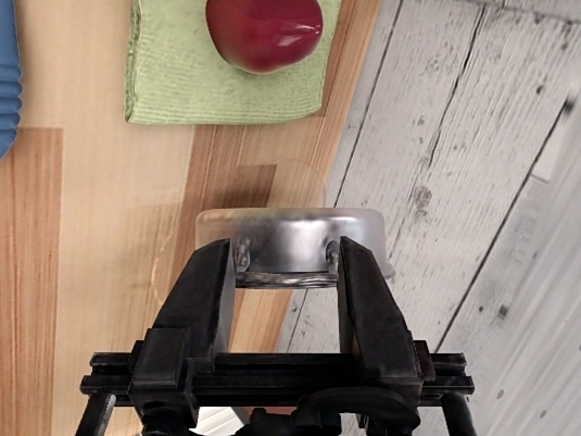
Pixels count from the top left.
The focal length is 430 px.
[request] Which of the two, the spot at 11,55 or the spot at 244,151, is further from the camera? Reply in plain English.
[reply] The spot at 244,151 is the farther one.
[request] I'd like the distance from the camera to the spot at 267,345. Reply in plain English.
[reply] Its depth is about 35.4 cm.
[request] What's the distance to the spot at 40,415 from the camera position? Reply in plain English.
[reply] Maybe 23.9 cm.
